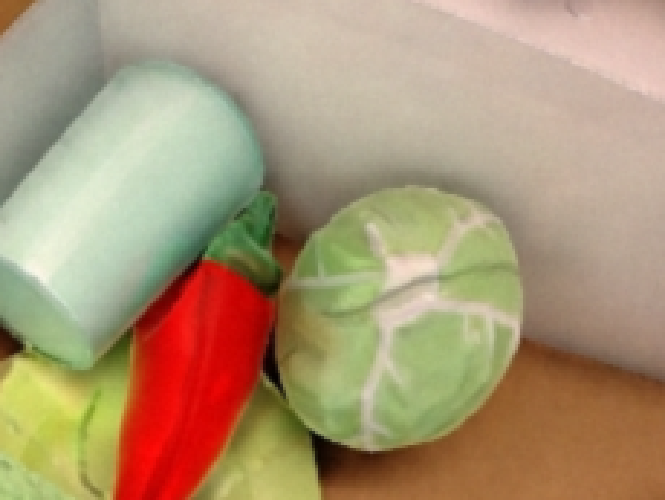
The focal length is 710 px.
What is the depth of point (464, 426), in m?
0.181
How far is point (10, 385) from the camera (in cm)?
16.1
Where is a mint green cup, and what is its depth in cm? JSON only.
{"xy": [76, 226], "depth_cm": 14.3}
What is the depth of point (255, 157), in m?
0.176
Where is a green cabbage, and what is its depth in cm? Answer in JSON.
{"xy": [435, 313], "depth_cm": 13.6}
